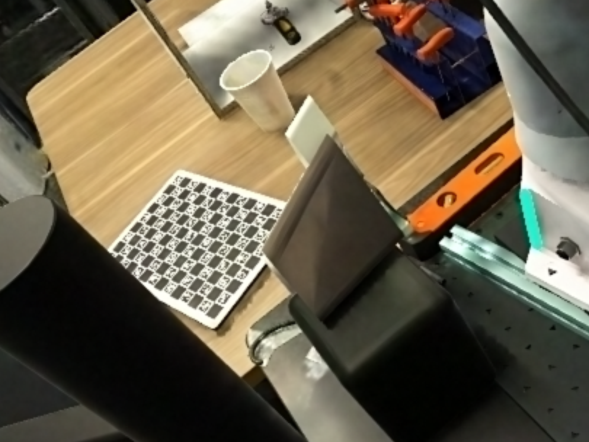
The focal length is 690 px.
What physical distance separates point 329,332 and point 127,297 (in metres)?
0.350

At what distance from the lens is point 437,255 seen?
649mm

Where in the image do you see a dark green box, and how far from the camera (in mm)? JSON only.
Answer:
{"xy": [432, 362], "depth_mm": 493}

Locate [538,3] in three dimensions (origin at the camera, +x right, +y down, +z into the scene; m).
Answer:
(0.141, -0.126, 0.392)

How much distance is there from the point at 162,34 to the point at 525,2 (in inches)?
31.23

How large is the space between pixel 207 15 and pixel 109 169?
46.6 cm

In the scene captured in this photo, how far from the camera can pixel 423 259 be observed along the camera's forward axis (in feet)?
2.124

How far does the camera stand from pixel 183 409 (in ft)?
0.587

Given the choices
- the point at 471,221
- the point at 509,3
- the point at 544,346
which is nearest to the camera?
the point at 509,3

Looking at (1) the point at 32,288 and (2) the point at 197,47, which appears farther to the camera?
(2) the point at 197,47

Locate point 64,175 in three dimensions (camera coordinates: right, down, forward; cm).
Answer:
(-44.2, -8.8, 134.5)

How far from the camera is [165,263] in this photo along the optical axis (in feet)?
3.224

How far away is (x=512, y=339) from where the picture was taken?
0.554 metres

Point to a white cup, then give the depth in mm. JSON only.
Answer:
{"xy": [263, 82], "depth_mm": 1032}

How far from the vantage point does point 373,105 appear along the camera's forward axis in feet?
3.385

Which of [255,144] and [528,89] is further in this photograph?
[255,144]

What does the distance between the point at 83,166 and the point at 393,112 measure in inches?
25.35

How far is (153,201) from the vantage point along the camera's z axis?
1099 mm

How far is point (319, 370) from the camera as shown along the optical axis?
0.642m
